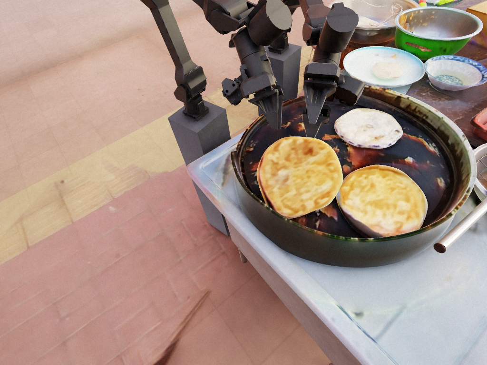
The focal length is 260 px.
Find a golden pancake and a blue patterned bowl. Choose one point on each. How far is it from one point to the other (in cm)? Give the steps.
Golden pancake: pixel (293, 180), depth ≈ 56.5 cm
Blue patterned bowl: pixel (466, 73), depth ≈ 83.6 cm
Gap across the image ≈ 69.9 cm
Depth gap = 83.6 − 56.5 = 27.1 cm
Distance = √(gap across the image² + depth gap²) = √(69.9² + 27.1²) = 75.0 cm
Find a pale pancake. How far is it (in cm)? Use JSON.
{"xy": [365, 133], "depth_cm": 70.6}
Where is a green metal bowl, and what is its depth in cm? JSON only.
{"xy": [453, 29], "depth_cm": 97.3}
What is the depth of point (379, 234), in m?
0.504
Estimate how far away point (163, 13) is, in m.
0.636
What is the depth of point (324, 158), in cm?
55.2
